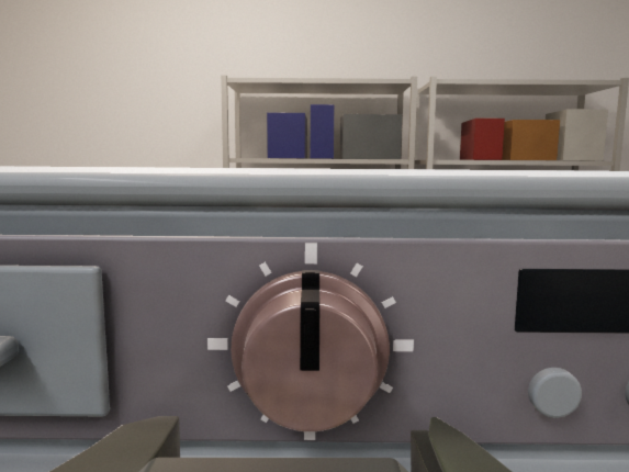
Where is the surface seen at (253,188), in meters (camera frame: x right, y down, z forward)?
(-0.019, -0.015, 0.144)

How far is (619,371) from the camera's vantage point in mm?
152

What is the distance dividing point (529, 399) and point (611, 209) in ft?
0.22

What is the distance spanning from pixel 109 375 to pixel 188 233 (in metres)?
0.05

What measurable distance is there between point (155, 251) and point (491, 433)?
124 mm

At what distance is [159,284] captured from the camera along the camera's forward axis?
0.15 m

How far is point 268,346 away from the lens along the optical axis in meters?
0.13

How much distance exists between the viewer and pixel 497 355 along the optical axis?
0.497 ft

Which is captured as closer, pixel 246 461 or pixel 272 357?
pixel 246 461

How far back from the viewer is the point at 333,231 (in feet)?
0.49

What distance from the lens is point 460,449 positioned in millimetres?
94

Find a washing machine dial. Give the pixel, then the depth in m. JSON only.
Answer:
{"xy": [318, 370], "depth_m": 0.132}

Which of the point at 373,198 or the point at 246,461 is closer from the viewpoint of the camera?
the point at 246,461

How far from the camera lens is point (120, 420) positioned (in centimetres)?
15.5

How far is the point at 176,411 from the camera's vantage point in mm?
155

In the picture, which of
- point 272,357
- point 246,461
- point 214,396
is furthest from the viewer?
point 214,396

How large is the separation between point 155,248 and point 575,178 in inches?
5.21

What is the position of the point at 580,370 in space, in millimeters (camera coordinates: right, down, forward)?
(86, 43, 152)
